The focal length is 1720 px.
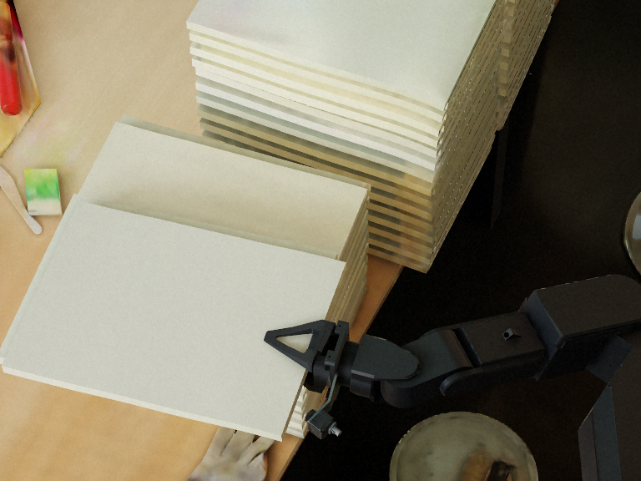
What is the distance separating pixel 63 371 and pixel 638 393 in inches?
28.66

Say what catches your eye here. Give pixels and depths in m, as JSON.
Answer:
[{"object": "small green box", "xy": [43, 201], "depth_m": 2.739}]

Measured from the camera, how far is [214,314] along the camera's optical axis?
220.5 cm

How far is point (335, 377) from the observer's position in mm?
2142

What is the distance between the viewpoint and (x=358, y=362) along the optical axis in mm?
2136

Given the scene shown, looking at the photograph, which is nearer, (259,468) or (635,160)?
(259,468)

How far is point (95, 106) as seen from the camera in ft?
9.38

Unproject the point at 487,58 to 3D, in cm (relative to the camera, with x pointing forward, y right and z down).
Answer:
(248.8, 24.2, -26.4)

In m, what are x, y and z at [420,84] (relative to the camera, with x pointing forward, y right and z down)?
(2.280, 0.132, -0.206)

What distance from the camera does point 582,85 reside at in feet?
12.70

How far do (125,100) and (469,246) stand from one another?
3.397ft

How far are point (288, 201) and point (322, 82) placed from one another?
17.1cm

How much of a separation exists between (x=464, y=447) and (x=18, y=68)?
982 mm

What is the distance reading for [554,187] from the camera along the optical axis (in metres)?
3.72

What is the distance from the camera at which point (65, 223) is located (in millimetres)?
2315

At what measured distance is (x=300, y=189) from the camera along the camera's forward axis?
7.812ft

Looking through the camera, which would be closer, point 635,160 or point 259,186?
point 259,186
